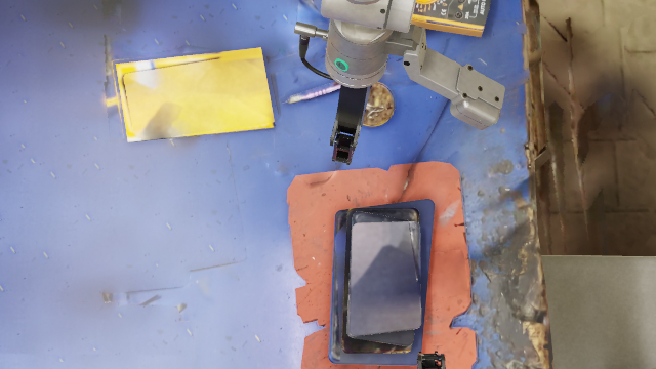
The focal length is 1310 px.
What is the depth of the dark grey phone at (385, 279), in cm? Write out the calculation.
Physical span ~ 12.1 cm
Opposite edges: (385, 222), (385, 333)
Span in pixels = 333 - 222 = 111 px
Distance = focal length * physical span / span in pixels = 1310 * 12.1 / 111 = 142.8 cm
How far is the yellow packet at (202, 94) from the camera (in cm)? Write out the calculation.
Physical span ~ 17.0 cm
Opposite edges: (122, 103), (268, 87)
Span in pixels = sqrt((268 - 122)**2 + (103 - 87)**2) = 147 px
Distance = focal length * physical span / span in pixels = 1310 * 17.0 / 147 = 151.5 cm
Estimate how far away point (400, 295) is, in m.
1.415
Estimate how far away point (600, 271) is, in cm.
197.3
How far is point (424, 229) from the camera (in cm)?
145.6
